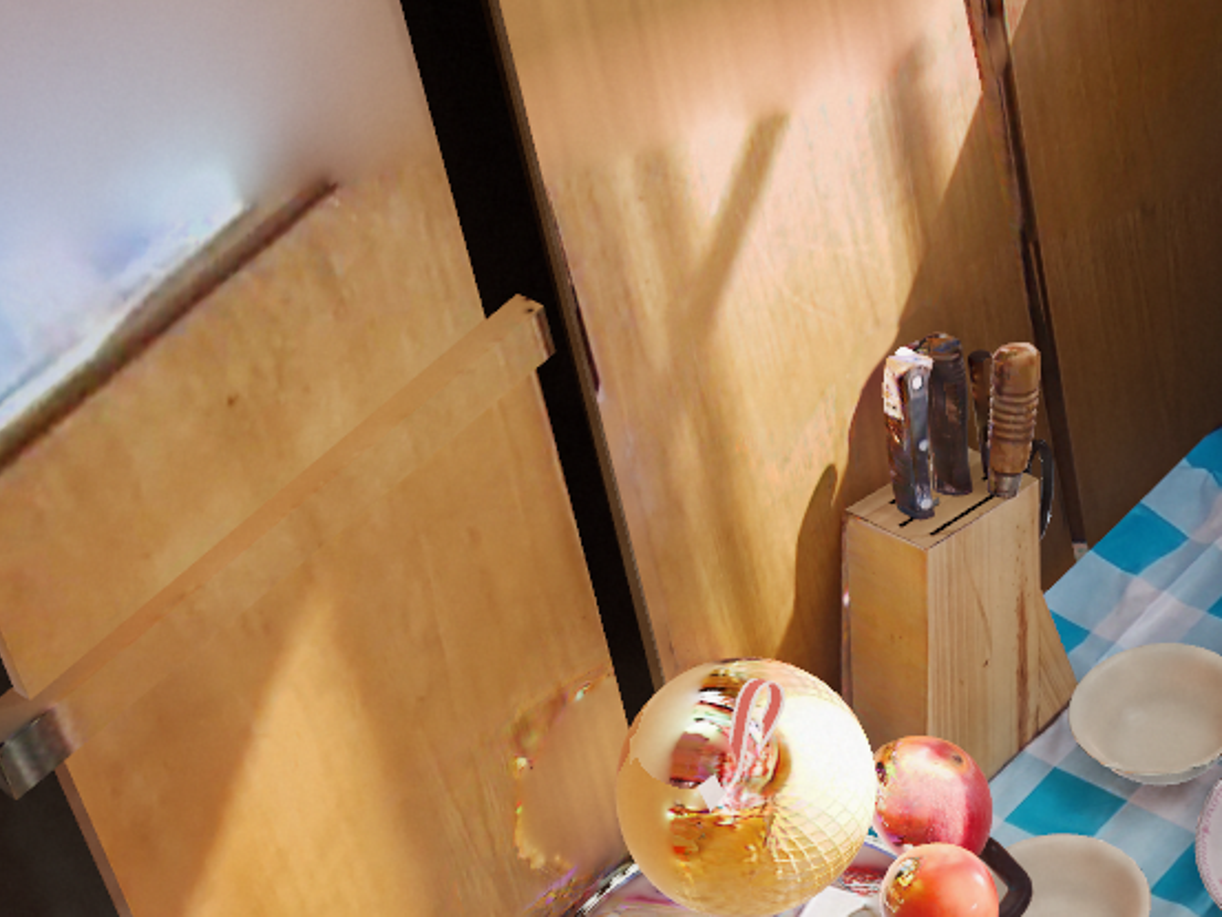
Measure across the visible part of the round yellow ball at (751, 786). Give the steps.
True size ≈ 15.1 cm
Endpoints: (614, 786), (875, 786)
Size in the image = 875 - 614 = 261 px
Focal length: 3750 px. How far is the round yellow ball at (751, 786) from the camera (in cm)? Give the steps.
Distance from the camera = focal length * true size / size in the image = 3750 * 15.1 / 261 = 217.0 cm
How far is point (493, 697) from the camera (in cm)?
215.3
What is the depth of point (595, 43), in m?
1.979
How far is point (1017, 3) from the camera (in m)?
2.247
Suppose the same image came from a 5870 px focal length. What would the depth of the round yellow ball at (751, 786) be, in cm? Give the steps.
Distance from the camera = focal length * true size / size in the image = 5870 * 15.1 / 261 = 339.6 cm
